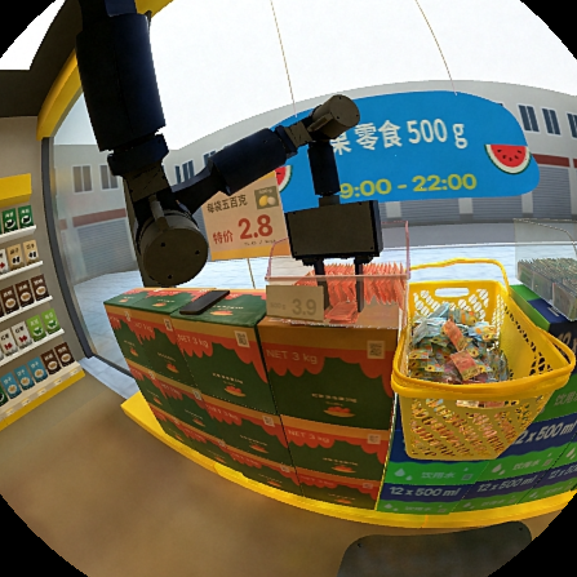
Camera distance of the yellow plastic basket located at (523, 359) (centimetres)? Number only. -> 32.3
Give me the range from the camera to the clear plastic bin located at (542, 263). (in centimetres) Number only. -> 31.5
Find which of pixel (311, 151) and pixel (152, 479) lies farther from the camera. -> pixel (152, 479)
